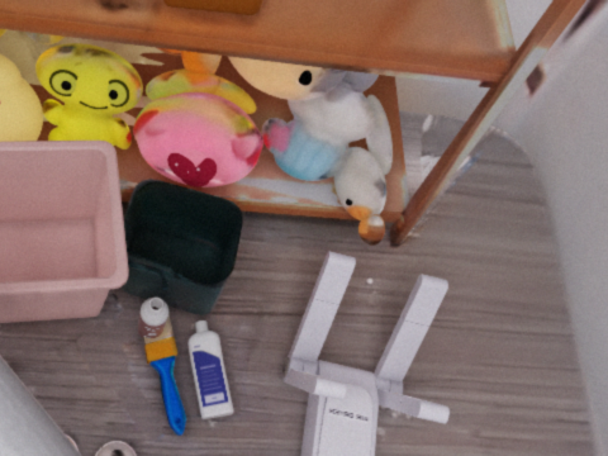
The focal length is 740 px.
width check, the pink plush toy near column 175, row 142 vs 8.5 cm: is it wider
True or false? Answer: true
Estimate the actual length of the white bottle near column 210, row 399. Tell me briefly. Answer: Maybe 12.4 cm.
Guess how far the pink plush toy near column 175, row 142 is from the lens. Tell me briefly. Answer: 105.6 cm or so.
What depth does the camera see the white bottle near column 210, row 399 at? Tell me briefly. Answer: Its depth is about 104.9 cm.
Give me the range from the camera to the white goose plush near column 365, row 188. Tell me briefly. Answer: 113.8 cm or so.
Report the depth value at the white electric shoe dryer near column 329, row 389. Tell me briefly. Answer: It's 89.0 cm away.
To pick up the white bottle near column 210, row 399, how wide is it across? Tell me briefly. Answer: Somewhere near 4.6 cm.
